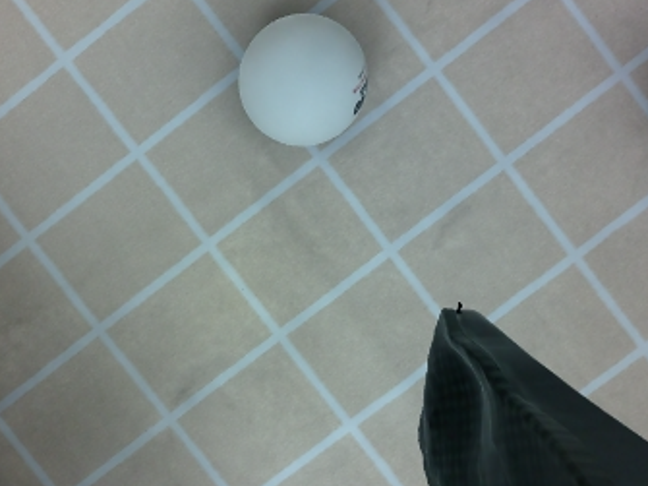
Is point [536, 173] at a shallower depth than the white table tennis ball @ [285, 82]? Write 1 for yes and 0 for no.
0
What distance separates point [426, 341] from the camera? Give it in cm. Digits only.
28.4
What's the distance to point [449, 91] from the camera position? Give it in cm. Digits only.
28.2
